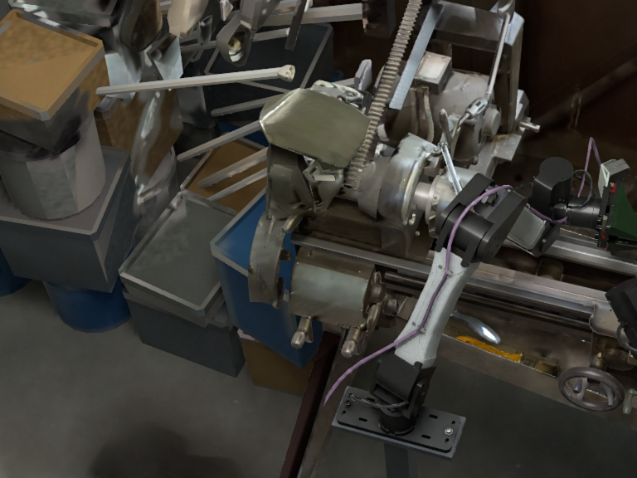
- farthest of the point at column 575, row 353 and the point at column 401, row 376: point at column 575, row 353
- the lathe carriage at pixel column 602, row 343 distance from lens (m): 2.8
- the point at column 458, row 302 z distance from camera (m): 2.9
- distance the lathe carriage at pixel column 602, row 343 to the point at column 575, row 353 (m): 0.2
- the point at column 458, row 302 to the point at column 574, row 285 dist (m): 0.2
